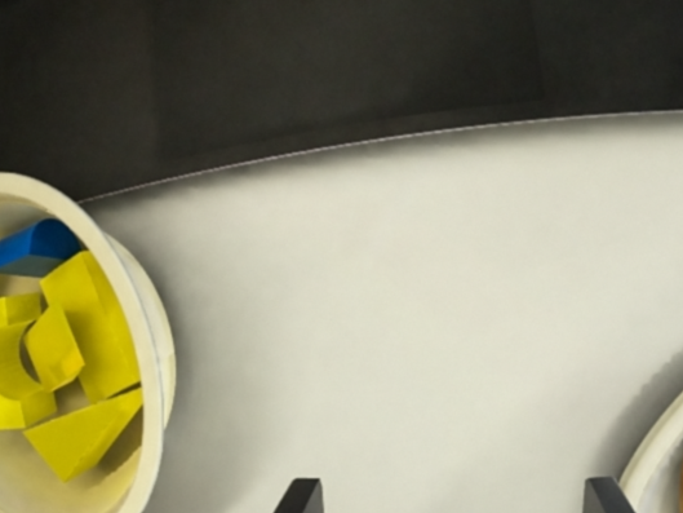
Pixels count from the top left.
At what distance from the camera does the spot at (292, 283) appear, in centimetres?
24.2cm.
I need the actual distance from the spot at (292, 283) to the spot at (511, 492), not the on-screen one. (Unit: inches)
Just about 5.0in.
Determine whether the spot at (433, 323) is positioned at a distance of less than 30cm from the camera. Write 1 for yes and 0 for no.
1
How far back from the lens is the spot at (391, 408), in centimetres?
The spot at (391, 408) sits about 23.7cm away.
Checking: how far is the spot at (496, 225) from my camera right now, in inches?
I'd say 8.9in.
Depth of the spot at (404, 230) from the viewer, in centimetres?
It's roughly 23.2cm from the lens.
